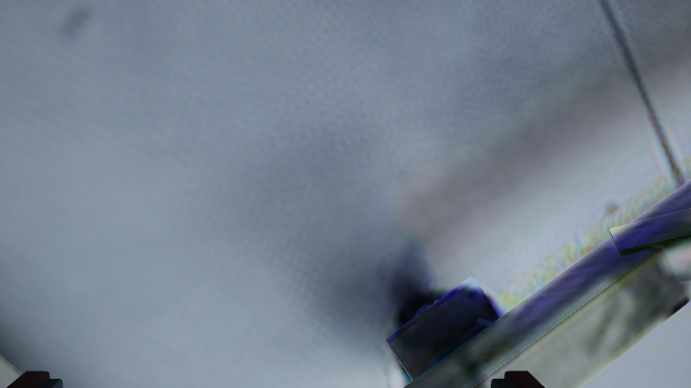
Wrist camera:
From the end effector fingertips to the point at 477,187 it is 6 inches.
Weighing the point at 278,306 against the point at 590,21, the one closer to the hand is the point at 278,306.
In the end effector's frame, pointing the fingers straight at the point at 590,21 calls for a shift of 6 inches right and 4 inches up.
